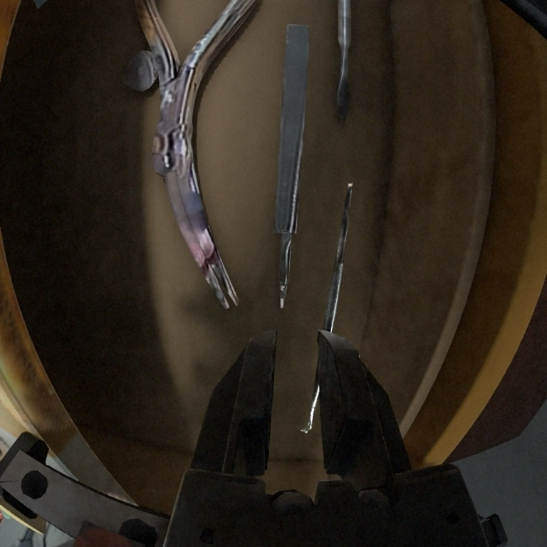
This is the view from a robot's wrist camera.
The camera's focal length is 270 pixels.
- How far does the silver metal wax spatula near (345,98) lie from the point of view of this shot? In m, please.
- Roughly 0.092 m from the viewpoint.
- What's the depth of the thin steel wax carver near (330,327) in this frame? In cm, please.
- 12.8 cm, roughly.
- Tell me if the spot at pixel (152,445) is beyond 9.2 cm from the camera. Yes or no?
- Yes
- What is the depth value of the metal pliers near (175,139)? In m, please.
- 0.092 m, roughly.
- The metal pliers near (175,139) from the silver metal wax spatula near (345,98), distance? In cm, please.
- I get 7.1 cm.
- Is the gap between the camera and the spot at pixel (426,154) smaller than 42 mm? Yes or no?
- No
